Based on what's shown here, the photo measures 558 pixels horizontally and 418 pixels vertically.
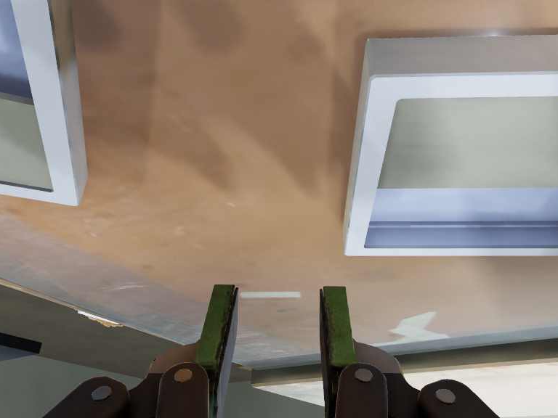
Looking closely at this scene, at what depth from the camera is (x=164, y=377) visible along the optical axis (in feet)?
0.38

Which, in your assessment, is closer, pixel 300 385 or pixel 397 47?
pixel 397 47

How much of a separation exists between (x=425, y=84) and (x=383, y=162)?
0.133 feet

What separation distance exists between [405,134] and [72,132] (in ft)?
0.37

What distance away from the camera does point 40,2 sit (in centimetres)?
11.2

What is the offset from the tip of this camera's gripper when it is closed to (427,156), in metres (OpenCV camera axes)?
(0.053, -0.055, 0.001)

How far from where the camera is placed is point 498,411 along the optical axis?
2.317 ft

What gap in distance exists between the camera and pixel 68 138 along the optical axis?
158 mm

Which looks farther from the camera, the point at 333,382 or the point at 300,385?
the point at 300,385

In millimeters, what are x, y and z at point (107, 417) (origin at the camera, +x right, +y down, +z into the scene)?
(-39, 47, 105)

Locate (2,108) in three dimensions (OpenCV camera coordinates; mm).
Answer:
(-88, -32, 147)

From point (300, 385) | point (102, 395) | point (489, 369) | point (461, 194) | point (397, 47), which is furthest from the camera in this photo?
point (300, 385)

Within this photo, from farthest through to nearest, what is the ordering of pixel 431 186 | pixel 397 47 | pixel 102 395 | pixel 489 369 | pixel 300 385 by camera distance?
pixel 300 385, pixel 489 369, pixel 431 186, pixel 397 47, pixel 102 395

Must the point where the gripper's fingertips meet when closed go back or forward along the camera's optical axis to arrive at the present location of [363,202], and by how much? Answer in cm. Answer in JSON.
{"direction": "forward", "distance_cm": 2.6}

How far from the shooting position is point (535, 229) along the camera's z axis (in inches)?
8.79

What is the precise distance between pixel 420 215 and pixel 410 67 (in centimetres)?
10.8

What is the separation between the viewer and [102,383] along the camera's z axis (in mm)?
113

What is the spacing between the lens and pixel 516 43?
0.430 ft

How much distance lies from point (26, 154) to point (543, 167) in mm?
188

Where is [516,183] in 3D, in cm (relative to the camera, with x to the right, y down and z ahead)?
(9.2, -1.0, 17.4)

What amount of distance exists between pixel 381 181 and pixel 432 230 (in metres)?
0.07

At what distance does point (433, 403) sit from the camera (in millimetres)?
105

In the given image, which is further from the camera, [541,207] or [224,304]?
[541,207]

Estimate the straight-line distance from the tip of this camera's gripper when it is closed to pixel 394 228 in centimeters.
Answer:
9.3

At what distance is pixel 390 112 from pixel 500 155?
49 millimetres

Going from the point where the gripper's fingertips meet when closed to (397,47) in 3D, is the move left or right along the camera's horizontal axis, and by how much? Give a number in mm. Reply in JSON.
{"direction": "right", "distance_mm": 35}

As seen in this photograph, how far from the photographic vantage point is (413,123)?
147 mm
